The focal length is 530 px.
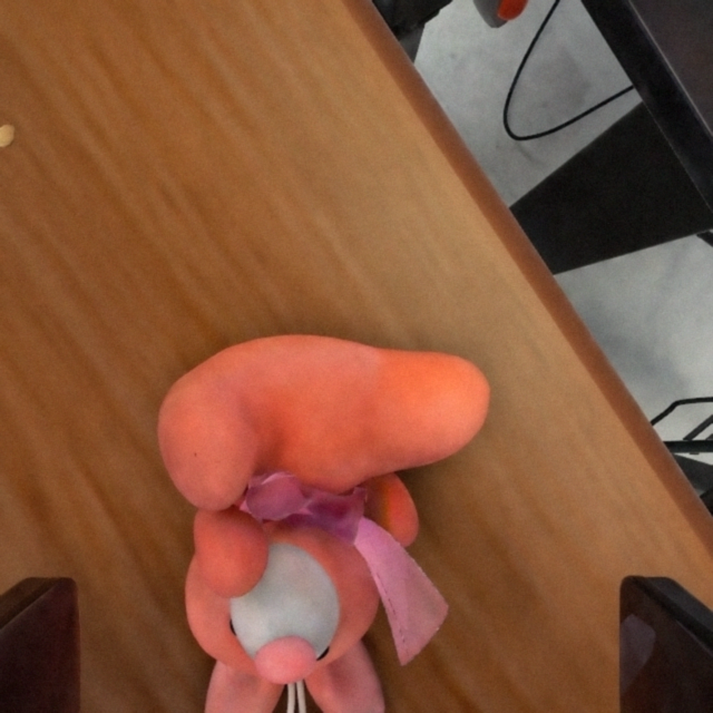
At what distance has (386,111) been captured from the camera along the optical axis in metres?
0.108

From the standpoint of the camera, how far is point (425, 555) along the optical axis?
0.113m

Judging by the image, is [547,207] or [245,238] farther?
[547,207]

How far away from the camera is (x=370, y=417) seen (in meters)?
0.084

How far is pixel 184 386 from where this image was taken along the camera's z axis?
0.073m

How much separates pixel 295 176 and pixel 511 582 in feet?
0.316

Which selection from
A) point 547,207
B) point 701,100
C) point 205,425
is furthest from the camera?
point 547,207

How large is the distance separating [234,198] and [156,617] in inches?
3.51

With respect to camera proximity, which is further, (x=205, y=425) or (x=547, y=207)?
(x=547, y=207)

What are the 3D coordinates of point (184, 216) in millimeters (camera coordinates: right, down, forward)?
(-35, -28, 109)

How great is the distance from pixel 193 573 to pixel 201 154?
0.080 metres

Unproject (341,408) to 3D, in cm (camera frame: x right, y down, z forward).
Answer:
(-0.2, 0.8, 8.0)

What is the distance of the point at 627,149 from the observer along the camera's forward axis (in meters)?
0.311

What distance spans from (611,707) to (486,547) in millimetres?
45

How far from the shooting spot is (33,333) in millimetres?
109

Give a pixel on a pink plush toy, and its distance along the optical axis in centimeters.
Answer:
(233, 435), 6.7 centimeters

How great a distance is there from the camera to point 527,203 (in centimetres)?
47.1

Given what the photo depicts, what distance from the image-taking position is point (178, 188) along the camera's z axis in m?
0.108
